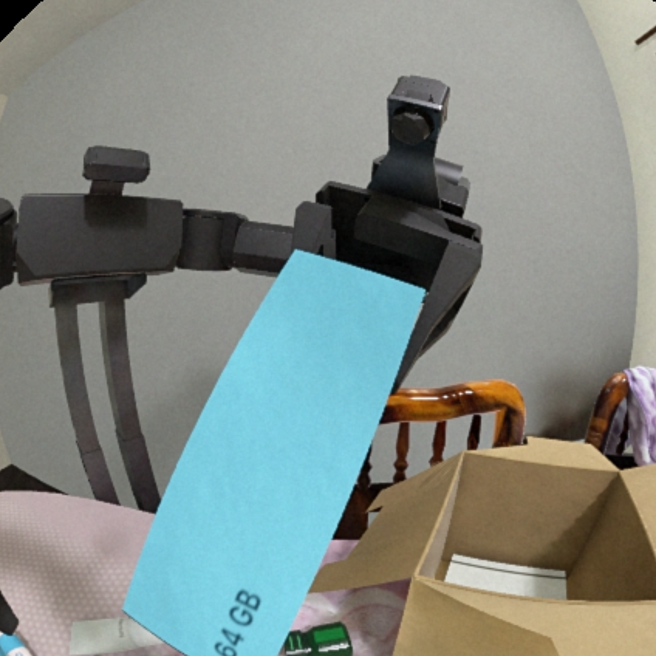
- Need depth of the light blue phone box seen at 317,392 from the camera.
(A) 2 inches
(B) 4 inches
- B
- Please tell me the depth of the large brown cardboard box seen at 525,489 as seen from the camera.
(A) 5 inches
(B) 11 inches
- B
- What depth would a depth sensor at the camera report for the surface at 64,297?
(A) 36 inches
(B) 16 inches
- B
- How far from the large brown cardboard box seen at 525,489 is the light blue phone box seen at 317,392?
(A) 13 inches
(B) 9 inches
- A
